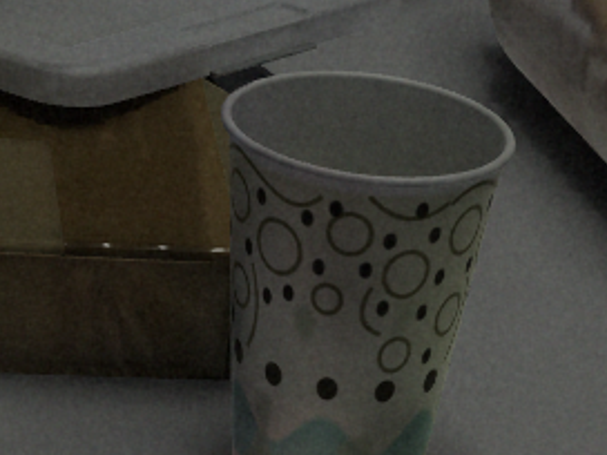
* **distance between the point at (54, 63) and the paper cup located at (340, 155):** 0.12 m
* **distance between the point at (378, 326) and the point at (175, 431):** 0.10 m
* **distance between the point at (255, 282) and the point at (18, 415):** 0.10 m
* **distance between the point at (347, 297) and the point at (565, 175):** 0.32 m
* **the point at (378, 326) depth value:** 1.09 m
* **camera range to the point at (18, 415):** 1.16 m
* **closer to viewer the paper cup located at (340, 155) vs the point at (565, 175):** the paper cup located at (340, 155)
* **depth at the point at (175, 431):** 1.16 m
